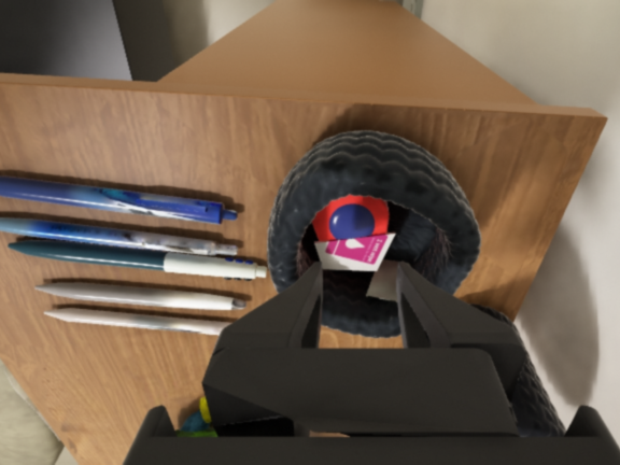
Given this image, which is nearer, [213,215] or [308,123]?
[308,123]

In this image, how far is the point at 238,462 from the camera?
0.075 metres

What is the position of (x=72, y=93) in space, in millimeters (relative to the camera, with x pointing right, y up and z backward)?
(-110, 65, -191)

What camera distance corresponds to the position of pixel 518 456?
0.070 m

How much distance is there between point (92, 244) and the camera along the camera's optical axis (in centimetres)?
24.1

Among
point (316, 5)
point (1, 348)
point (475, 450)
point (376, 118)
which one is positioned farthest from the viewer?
point (316, 5)

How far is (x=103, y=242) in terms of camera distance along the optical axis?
0.231m

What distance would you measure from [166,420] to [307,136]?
143 mm

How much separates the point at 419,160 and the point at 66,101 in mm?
169

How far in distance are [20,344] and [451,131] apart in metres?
0.334

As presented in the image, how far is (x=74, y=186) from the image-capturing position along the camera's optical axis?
0.215 m

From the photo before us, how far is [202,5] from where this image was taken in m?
0.887

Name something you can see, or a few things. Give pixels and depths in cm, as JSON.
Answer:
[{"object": "pink wipe sachet", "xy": [369, 256], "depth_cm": 20.3}, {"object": "blue silver pen", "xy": [109, 236], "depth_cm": 23.0}, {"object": "white pen", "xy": [191, 301], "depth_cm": 25.7}]

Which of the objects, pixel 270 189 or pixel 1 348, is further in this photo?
pixel 1 348

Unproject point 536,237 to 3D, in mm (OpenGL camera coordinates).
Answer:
(139, -3, -222)

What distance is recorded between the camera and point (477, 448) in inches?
2.85

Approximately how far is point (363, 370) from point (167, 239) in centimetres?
17.2

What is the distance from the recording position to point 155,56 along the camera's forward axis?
82.7cm
